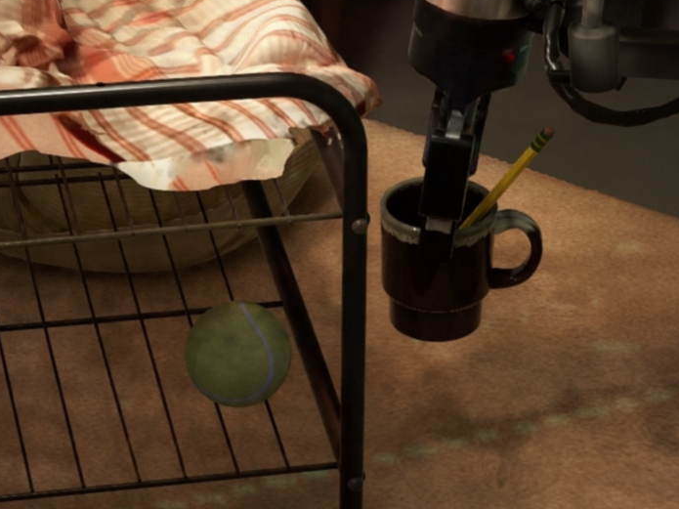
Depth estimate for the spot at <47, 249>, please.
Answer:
approximately 2.63 metres
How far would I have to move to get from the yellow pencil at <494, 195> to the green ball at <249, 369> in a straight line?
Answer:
approximately 0.24 metres
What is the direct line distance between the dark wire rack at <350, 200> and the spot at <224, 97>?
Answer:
approximately 0.10 metres
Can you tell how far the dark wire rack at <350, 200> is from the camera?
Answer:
approximately 2.10 metres
